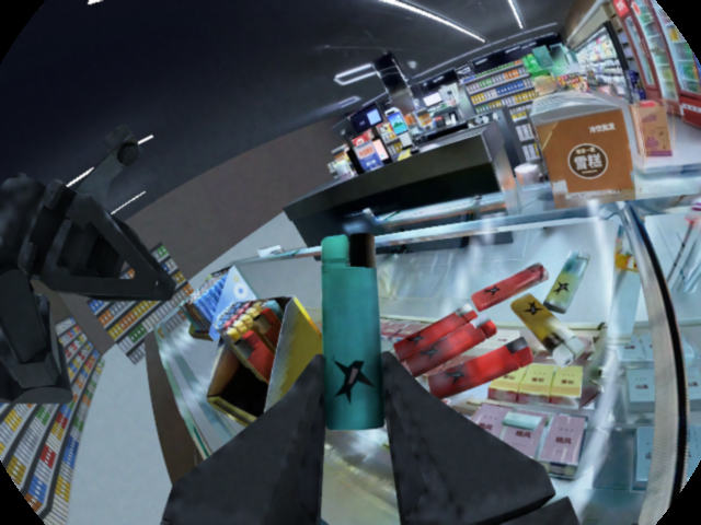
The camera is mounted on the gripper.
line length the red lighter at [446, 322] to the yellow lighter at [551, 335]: 9.6 cm
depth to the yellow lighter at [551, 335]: 16.0 cm
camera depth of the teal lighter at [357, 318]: 10.5 cm
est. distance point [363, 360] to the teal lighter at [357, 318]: 1.6 cm
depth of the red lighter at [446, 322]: 23.5 cm
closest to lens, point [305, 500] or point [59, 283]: point [305, 500]
